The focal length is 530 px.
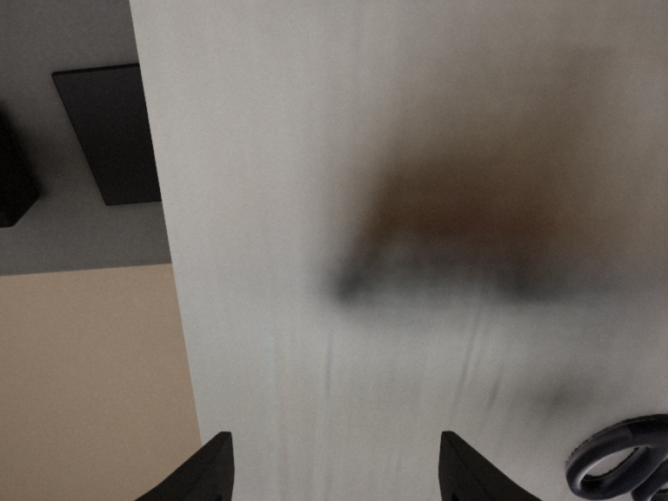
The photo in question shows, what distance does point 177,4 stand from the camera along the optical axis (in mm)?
123

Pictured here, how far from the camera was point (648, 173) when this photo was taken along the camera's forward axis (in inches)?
5.77

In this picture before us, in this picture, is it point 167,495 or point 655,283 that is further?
point 655,283

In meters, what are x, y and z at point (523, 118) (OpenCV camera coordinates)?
(0.049, -0.034, 0.138)

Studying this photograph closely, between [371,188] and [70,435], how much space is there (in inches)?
63.30

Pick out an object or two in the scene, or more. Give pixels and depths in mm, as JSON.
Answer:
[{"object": "black handled scissors", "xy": [651, 458], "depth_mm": 211}]

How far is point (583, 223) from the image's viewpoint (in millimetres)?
157

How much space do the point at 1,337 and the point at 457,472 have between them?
1405 mm

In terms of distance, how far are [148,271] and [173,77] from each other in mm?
1055

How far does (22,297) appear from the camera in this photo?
117.4cm

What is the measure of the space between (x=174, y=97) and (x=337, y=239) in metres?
0.061

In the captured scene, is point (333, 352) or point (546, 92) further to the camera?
point (333, 352)

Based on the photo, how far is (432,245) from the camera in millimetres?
162

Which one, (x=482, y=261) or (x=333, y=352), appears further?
(x=333, y=352)

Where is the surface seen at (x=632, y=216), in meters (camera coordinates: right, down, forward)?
(0.087, -0.010, 0.155)

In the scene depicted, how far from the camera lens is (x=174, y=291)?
115.6cm

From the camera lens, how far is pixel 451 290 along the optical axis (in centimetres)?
17.3

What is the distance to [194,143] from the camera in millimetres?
144
